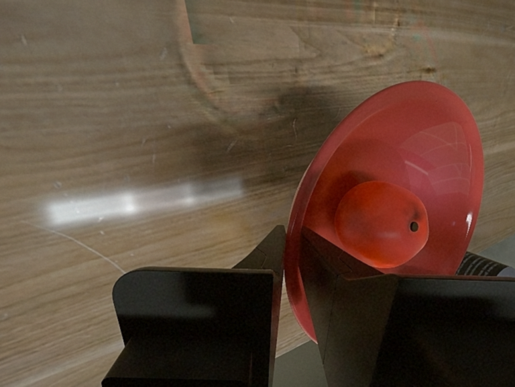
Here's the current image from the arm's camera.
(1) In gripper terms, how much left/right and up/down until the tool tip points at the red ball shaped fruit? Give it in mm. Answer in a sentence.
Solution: The move is 59 millimeters right and 9 millimeters up.
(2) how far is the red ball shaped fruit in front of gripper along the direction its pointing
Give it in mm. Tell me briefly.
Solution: 9 millimeters.
